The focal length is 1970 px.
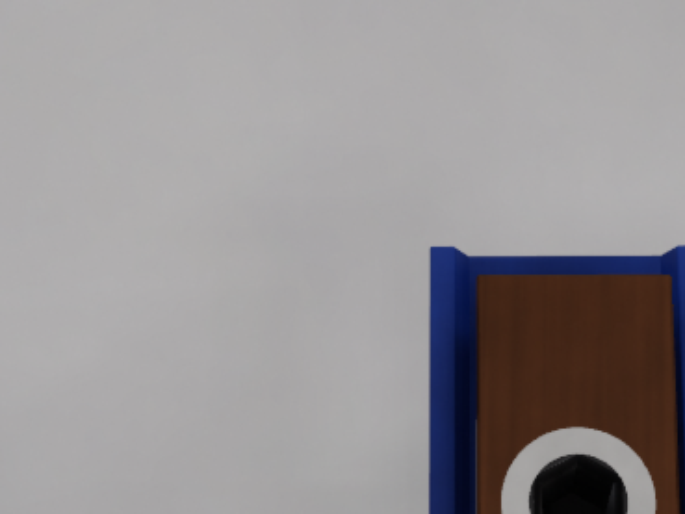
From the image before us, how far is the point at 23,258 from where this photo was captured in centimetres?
27.8

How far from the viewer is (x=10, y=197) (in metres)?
0.28

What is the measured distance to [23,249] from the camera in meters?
0.28

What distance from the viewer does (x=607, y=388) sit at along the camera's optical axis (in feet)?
0.59

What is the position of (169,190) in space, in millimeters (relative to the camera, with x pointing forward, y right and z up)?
(281, -24, 9)

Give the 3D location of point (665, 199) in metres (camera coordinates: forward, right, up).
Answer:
(0.276, 0.045, 0.008)

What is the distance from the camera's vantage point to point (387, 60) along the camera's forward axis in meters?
0.29

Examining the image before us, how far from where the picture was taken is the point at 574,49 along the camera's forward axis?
0.934 feet

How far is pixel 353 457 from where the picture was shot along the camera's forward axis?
0.872ft

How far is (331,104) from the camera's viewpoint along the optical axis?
284 millimetres

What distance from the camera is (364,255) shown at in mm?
276
